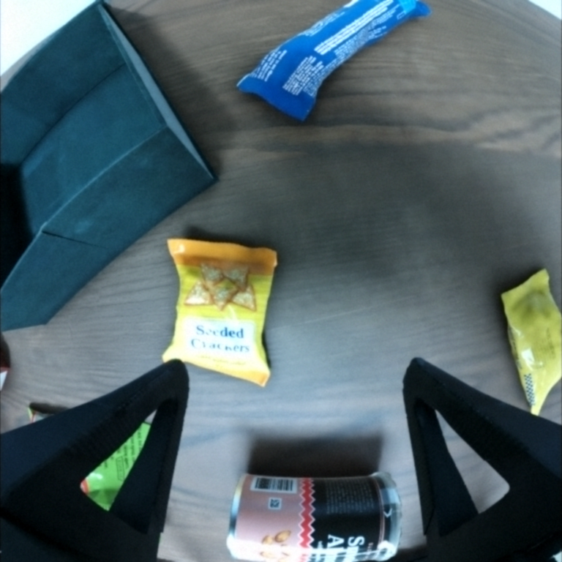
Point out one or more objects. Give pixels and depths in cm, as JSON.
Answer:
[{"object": "blue wrapped snack bar", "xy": [299, 74], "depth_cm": 14.2}, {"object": "small yellow snack packet", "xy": [207, 301], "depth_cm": 14.3}]

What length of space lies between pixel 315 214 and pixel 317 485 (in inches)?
6.84

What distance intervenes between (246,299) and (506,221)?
201 mm

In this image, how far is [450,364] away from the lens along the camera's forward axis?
0.534 ft

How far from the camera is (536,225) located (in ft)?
0.515

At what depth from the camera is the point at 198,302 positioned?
0.143m

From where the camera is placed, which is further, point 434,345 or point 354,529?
point 434,345

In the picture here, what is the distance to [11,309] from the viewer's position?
0.121m

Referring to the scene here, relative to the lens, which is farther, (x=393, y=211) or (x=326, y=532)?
(x=393, y=211)

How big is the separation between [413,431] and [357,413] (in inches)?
3.83

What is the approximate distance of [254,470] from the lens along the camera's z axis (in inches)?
6.73

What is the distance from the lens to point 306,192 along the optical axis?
0.168m

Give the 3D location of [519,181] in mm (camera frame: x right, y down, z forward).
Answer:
(200, -83, 158)

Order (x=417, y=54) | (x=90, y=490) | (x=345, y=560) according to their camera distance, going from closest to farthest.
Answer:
(x=345, y=560), (x=90, y=490), (x=417, y=54)

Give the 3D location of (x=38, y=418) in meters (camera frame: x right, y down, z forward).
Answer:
(-0.234, 0.132, 0.167)

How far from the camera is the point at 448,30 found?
15.8 cm

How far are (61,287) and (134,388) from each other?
0.147 metres

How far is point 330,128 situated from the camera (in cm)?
16.7
